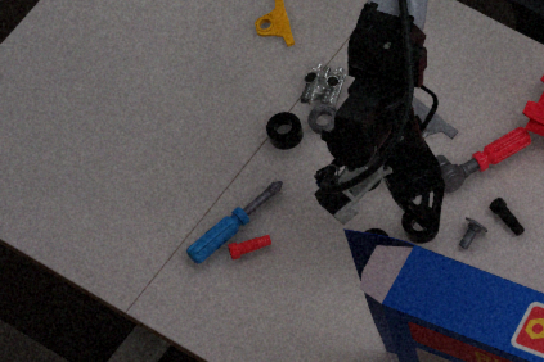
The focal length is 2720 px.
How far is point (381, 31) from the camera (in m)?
3.128
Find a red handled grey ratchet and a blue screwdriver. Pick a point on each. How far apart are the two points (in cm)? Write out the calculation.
Red handled grey ratchet: pixel (479, 162), depth ≈ 341.9 cm
Blue screwdriver: pixel (241, 215), depth ≈ 342.0 cm
Offset in the image plane ≈ 30.6 cm
Depth offset = 342.0 − 341.9 = 0.1 cm
Distance = √(offset in the image plane² + depth offset²) = √(30.6² + 0.1²) = 30.6 cm
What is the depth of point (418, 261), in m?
3.028
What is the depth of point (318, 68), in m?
3.535
